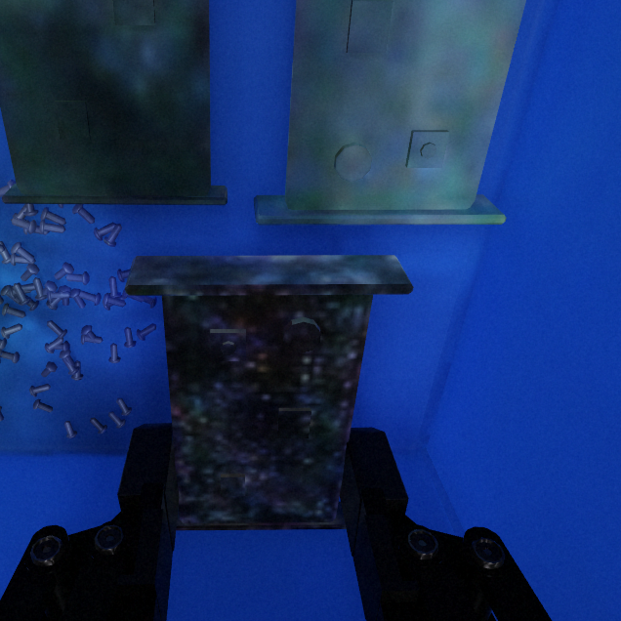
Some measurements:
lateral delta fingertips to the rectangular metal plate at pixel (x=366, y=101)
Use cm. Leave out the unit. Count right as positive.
1.6
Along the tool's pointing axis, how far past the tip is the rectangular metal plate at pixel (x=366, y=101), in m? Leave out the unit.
0.014
